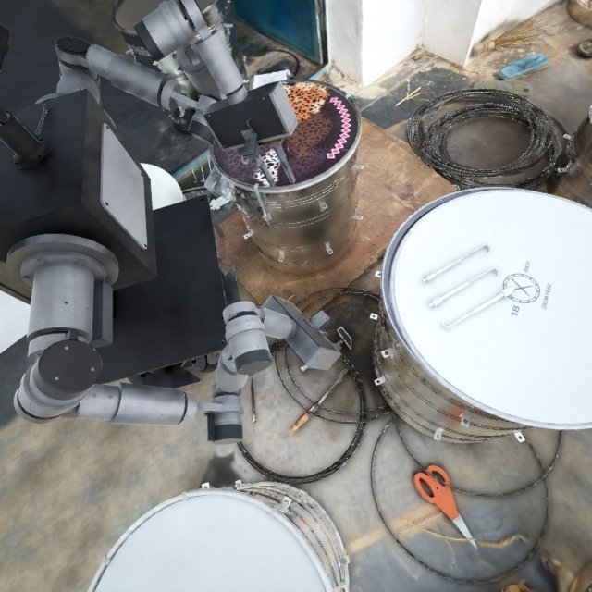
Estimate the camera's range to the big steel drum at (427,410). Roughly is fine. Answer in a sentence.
The range from the camera to the big steel drum at (427,410) is 31 inches.

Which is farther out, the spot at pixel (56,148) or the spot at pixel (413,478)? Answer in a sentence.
Depth comparison of the spot at pixel (56,148) and the spot at pixel (413,478): the farther is the spot at pixel (413,478).

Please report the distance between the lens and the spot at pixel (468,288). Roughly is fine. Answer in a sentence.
In this image, the depth of the spot at pixel (468,288) is roughly 26 inches.

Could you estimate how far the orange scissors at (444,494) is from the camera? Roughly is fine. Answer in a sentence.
In camera coordinates, the orange scissors at (444,494) has a depth of 37 inches.

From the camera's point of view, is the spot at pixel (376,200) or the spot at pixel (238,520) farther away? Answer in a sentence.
As for the spot at pixel (238,520) and the spot at pixel (376,200), the farther away is the spot at pixel (376,200).

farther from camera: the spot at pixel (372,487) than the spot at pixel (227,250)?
nope

